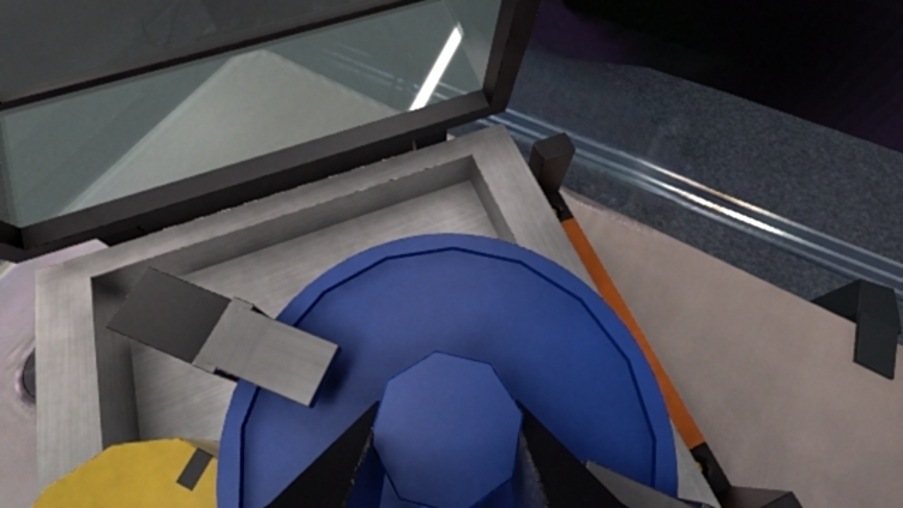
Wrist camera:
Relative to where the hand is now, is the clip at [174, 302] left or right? left
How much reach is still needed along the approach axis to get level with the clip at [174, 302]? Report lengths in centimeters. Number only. 1.0
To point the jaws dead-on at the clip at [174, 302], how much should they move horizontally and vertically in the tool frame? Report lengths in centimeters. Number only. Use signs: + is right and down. (-4.7, -1.5)
